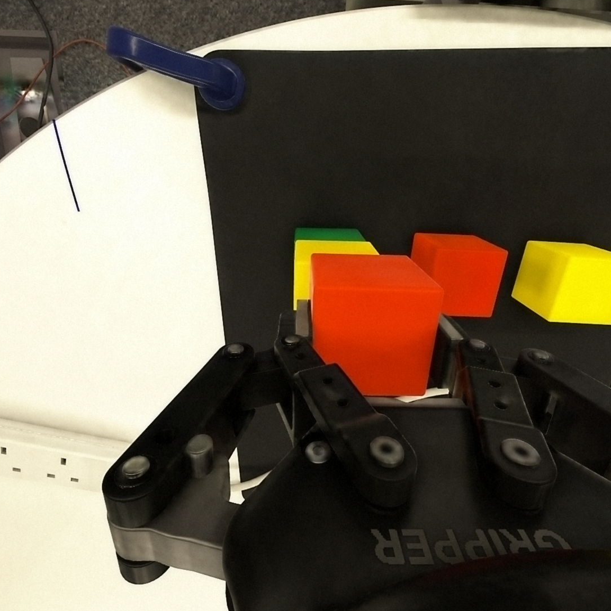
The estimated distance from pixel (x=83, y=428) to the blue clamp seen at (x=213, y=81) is 344 millimetres.
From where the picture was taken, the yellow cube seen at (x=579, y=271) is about 236 millimetres away.
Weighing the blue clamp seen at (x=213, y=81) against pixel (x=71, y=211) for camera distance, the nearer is the blue clamp seen at (x=213, y=81).
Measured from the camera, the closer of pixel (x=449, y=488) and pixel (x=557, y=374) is pixel (x=449, y=488).
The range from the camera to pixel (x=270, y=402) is 117 millimetres.
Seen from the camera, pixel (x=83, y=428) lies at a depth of 354 millimetres.
